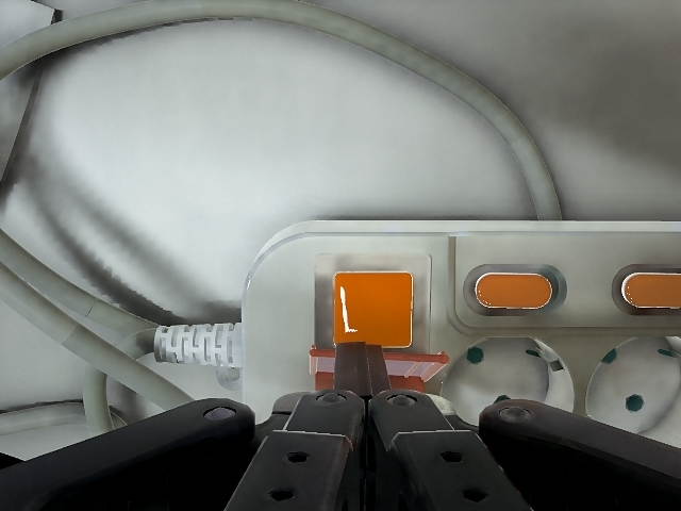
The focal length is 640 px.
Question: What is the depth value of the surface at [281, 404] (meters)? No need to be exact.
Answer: Roughly 0.12 m from the viewpoint.

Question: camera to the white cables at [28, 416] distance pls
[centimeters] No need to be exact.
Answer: 22 cm or so.

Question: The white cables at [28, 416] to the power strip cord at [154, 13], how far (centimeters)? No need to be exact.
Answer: About 14 cm, straight-line.

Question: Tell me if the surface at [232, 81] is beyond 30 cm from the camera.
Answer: no

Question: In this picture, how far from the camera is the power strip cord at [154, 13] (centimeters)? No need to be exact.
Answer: Approximately 20 cm.

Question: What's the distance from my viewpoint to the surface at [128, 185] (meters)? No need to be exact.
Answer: About 0.22 m from the camera.

